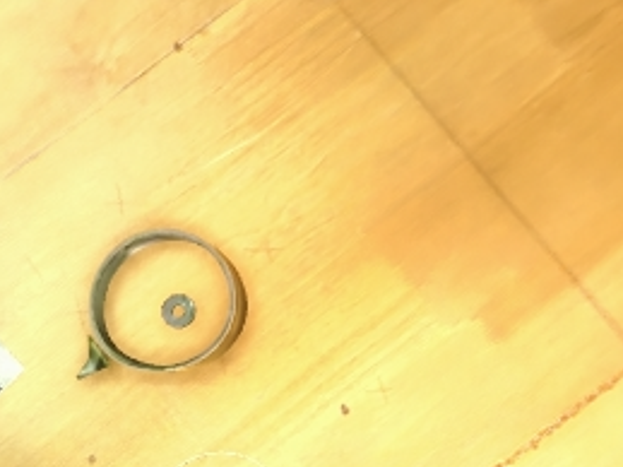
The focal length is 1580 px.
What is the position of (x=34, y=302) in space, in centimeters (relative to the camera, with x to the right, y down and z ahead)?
(-15.7, 3.9, 89.8)

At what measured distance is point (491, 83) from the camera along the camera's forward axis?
0.900 metres

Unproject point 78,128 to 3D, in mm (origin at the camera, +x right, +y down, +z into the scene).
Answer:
(-135, -60, 917)

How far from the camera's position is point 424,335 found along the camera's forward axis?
2.867ft

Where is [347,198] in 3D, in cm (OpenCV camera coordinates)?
(2.0, -2.0, 89.4)

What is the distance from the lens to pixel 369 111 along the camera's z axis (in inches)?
35.55

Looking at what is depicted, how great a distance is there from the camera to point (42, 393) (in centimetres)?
88.7

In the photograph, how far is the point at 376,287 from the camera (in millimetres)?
882

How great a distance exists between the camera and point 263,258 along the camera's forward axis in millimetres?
891

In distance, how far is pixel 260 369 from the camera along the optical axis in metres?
0.879

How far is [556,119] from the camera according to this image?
892 mm

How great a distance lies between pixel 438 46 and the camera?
2.975ft
